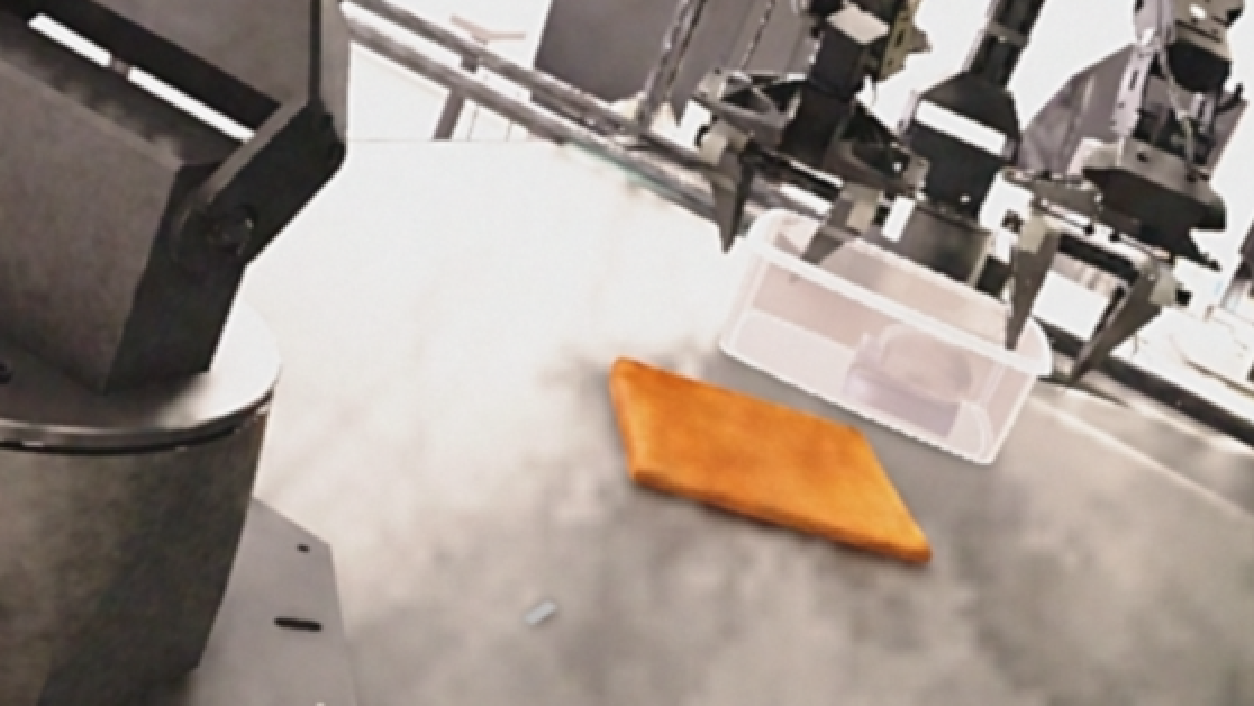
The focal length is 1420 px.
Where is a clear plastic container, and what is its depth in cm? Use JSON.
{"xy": [942, 358], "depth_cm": 86.1}
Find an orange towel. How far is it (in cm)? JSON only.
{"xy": [753, 473], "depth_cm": 68.5}
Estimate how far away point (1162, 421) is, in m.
1.113
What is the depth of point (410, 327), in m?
0.705
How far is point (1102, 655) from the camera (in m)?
0.674
